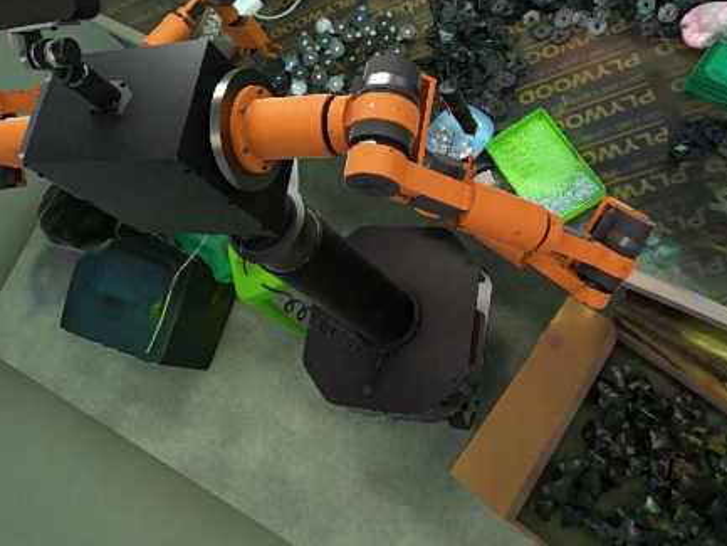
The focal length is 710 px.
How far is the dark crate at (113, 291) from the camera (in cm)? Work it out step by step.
True span ≈ 57.9 cm
Opposite edges: (74, 269), (224, 326)
Apparent span = √((224 - 74)² + (326 - 269)²) = 160 px
Distance from the camera = focal length × true span / apparent span = 710 × 57.9 / 160 = 256.9 cm
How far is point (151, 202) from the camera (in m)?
1.066
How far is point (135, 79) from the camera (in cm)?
97.1
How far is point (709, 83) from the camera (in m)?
1.393
